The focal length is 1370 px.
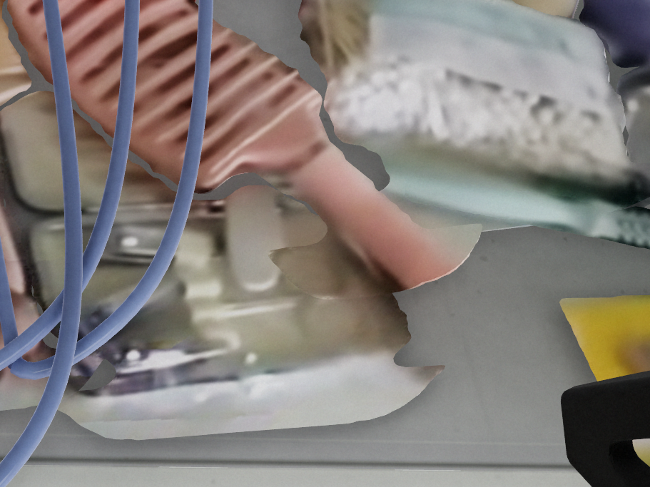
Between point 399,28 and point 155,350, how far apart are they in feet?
0.603

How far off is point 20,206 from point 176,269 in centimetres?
5.8

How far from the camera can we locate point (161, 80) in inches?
20.08

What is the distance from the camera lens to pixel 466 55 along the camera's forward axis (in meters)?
0.549

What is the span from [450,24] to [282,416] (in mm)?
198

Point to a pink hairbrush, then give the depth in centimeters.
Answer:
(280, 118), 50.5 centimeters

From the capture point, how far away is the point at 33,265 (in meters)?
0.456

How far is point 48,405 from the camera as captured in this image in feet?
1.303

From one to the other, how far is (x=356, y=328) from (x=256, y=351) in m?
0.039

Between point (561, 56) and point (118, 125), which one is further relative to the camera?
point (561, 56)

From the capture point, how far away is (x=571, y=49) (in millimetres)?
568

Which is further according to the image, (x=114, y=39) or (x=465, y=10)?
(x=465, y=10)

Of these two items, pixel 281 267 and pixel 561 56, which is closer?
pixel 281 267

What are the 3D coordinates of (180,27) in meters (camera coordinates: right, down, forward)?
(-0.056, -0.084, 0.530)

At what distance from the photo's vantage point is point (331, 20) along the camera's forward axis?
55.6 cm

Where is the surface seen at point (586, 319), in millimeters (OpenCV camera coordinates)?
(97, 28, 507)

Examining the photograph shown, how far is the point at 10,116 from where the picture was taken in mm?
498

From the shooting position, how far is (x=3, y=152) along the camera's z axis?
485mm
